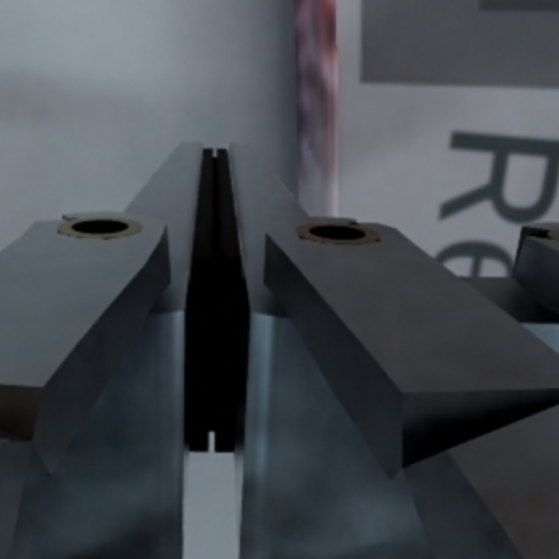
Taking depth into account, the surface at (291, 208) and the surface at (333, 433) are 34 millimeters apart.
The camera is separated from the surface at (291, 208) by 77 millimeters.
For the surface at (333, 433) versus the surface at (92, 97), the deeper object is the surface at (92, 97).
How much farther the surface at (223, 14) is than the surface at (382, 441) from the camera: 149 millimeters.
Seen from the camera, the surface at (475, 178) lies at a depth of 160 millimeters.
From the surface at (475, 178) to the surface at (95, 48) it is 99 millimeters.
